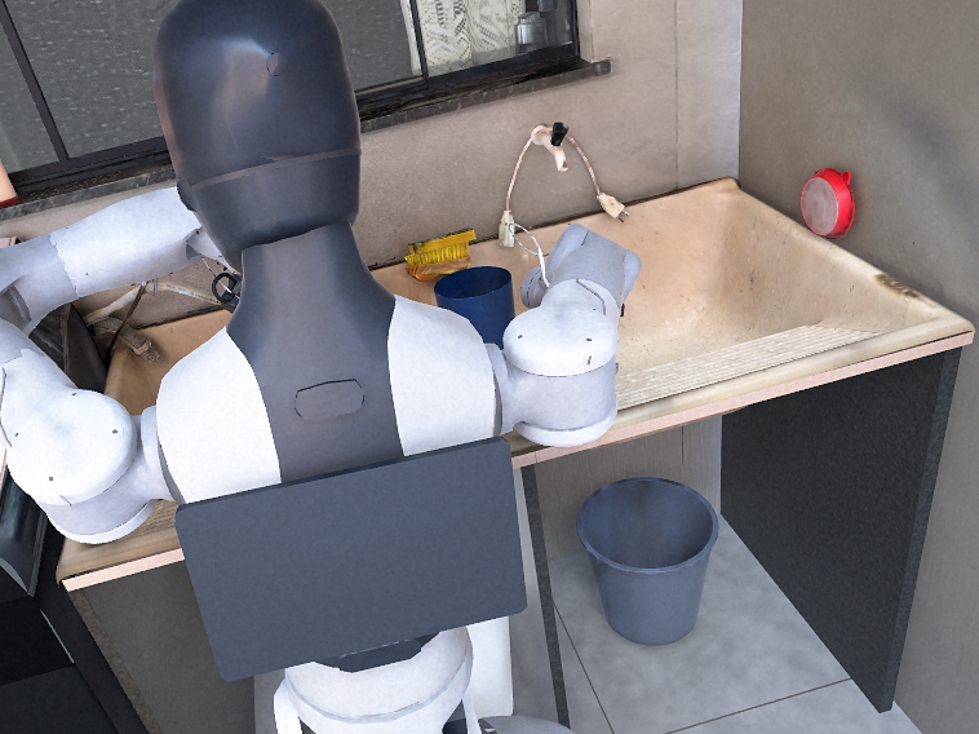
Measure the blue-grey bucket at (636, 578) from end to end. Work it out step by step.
Real size: about 36.0 cm
Edge pixels: (620, 635), (659, 478)
Apparent size = sqrt((659 - 620)^2 + (635 - 478)^2) = 162 px
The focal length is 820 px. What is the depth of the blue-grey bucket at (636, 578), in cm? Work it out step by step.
Depth = focal length * real size / apparent size = 820 * 36.0 / 162 = 182.2 cm
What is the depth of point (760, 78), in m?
1.477
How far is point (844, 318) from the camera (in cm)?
131.7
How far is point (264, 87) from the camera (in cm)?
59.5
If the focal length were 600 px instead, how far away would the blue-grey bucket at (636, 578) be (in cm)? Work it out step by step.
Depth = focal length * real size / apparent size = 600 * 36.0 / 162 = 133.3 cm
